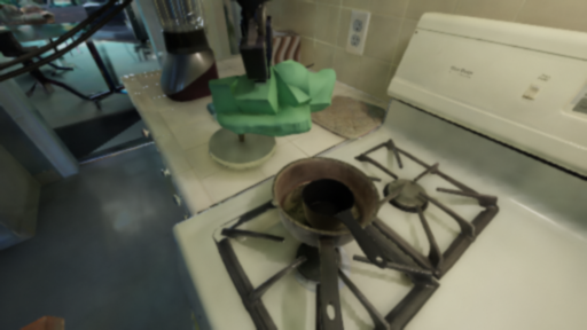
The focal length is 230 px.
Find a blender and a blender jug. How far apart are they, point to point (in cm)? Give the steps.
Blender: at (184, 78), depth ≈ 68.0 cm
Blender jug: at (178, 14), depth ≈ 60.2 cm
Difference in the image plane ≈ 13.8 cm
Depth difference = 68.0 - 60.2 = 7.8 cm
Distance = √(difference in the image plane² + depth difference²) = √(13.8² + 7.8²) = 15.9 cm
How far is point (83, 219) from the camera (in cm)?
148.4
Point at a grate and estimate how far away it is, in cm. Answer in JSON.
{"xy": [461, 241], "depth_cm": 37.3}
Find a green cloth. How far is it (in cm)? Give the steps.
Pixel: (273, 115)
Edges: (216, 115), (333, 87)
Size in the image = √((333 - 216)² + (115 - 87)²) = 120 px
Physical size ≈ 17.8 cm
Depth = focal length × physical size / size in the image = 230 × 17.8 / 120 = 34.1 cm
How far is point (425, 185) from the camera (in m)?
0.492
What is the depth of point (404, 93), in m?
0.508
